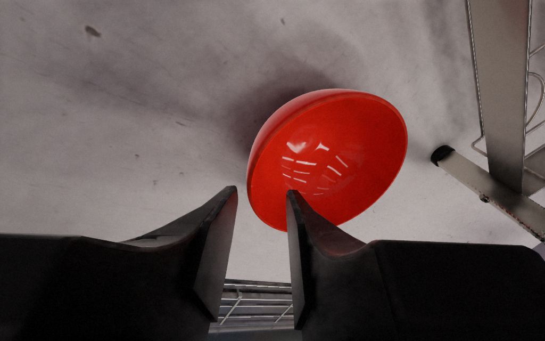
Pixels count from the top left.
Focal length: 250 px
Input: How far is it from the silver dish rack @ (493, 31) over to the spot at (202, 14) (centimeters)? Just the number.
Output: 15.6
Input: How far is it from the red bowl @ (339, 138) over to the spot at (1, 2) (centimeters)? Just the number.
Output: 21.0
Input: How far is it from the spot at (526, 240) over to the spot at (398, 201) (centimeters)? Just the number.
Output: 44.7
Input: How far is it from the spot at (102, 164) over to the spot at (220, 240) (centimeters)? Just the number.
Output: 12.9
